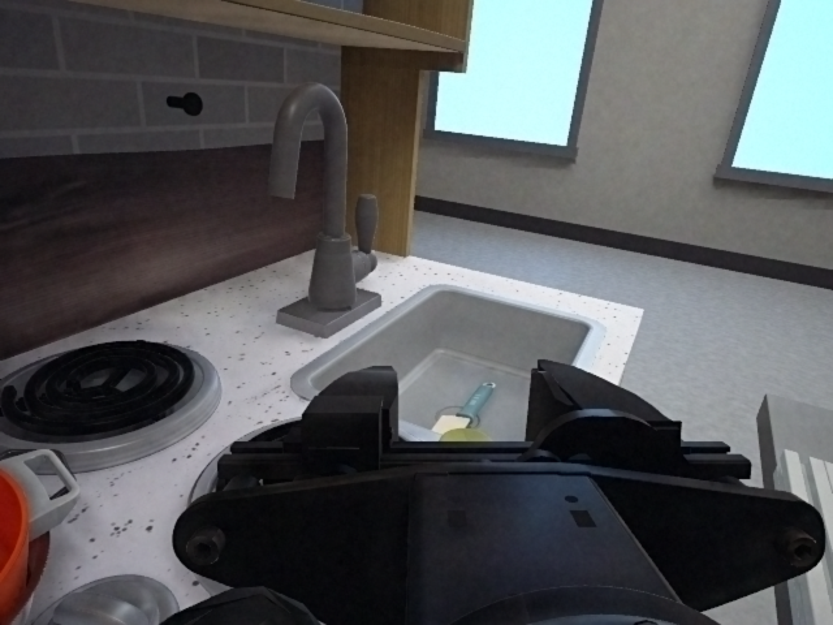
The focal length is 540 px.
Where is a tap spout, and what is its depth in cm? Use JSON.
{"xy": [335, 168], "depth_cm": 43.4}
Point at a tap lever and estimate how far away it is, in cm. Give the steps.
Location: (365, 206)
Endpoints: (366, 194), (366, 253)
Size in the image = 253 - 194 = 59 px
Real size ≈ 5.6 cm
Depth = focal length · real size / size in the image = 540 · 5.6 / 59 = 51.3 cm
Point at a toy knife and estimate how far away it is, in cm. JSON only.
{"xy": [486, 392], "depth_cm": 49.9}
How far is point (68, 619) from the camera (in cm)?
19.3
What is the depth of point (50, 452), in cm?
21.8
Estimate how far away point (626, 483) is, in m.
0.083
